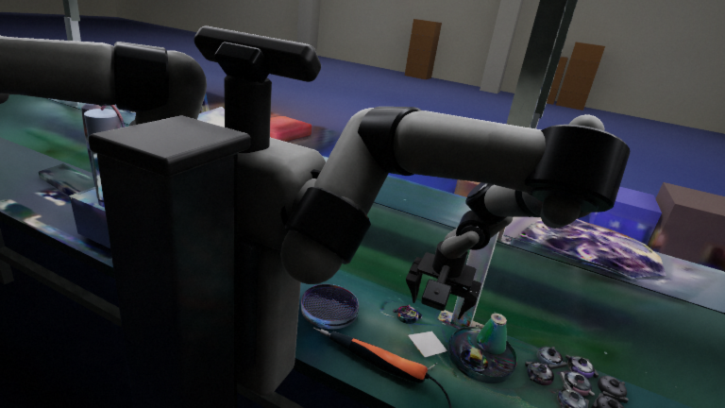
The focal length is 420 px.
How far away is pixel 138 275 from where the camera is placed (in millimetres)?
483

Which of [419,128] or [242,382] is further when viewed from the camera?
[242,382]

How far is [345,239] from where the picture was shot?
510 millimetres

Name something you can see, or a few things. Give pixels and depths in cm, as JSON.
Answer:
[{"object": "dark round tray", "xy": [461, 341], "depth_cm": 90.6}, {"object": "round dish", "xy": [344, 305], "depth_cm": 97.0}]

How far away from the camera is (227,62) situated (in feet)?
1.708

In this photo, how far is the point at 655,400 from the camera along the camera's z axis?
0.844 metres

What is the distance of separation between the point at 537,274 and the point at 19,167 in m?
1.708

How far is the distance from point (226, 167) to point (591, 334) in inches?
37.12

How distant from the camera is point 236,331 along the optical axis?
0.622m

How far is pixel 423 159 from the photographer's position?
494 mm

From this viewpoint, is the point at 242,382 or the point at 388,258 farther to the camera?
the point at 388,258

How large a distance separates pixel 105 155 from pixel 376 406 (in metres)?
0.613

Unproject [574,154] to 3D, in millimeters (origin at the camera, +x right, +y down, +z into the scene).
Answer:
(199, -46, 398)

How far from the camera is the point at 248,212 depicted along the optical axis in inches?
22.57

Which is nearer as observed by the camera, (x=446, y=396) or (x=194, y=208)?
(x=194, y=208)

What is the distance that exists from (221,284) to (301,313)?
43.5 cm

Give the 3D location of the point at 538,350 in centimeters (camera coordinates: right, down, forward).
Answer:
(38.0, 31.7, 91.6)

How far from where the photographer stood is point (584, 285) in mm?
1204
